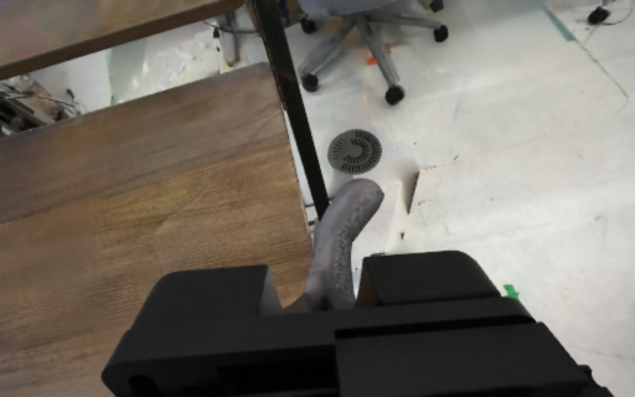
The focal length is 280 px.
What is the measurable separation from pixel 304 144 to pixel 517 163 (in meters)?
0.95

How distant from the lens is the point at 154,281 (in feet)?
1.09

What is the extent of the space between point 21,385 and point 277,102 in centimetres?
44.3

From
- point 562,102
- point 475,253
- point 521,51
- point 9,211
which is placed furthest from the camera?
point 521,51

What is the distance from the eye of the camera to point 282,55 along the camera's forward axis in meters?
0.43

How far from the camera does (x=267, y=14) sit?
1.306 feet

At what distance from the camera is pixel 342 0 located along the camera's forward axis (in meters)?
0.97

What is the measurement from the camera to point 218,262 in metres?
0.33

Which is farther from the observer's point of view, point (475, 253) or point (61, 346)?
point (475, 253)

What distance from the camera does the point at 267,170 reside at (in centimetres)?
36.9

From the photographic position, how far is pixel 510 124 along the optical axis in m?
1.12

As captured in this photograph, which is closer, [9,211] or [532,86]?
[9,211]

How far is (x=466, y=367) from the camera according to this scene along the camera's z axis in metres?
0.04

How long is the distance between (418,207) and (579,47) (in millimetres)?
1022

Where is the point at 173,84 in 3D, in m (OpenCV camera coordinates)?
(-0.753, -0.591, 1.477)

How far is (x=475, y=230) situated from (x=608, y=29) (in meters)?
1.13

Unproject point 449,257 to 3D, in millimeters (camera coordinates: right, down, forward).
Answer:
(23, 10, 50)
